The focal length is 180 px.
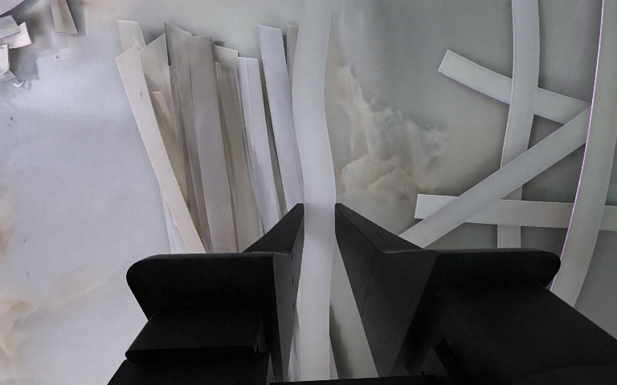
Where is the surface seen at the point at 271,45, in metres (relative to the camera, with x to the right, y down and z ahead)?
(-0.030, -0.116, 0.146)

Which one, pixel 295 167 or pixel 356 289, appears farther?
pixel 295 167

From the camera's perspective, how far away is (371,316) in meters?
0.066

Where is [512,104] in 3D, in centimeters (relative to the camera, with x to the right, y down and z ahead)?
(15.8, -6.8, 14.3)

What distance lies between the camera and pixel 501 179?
0.143 metres

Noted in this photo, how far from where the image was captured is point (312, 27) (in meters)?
0.110

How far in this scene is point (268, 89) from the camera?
14.7cm

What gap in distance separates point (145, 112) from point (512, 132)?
283mm

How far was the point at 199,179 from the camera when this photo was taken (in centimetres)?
14.3

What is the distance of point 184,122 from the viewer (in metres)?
0.145

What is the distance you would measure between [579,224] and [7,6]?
0.461 meters

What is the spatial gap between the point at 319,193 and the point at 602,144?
21.0 centimetres

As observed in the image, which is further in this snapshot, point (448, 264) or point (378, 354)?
point (378, 354)

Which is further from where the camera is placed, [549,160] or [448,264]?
[549,160]

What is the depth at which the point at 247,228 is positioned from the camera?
0.464ft

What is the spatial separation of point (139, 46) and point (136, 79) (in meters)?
0.028

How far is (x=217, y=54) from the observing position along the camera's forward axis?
148 mm
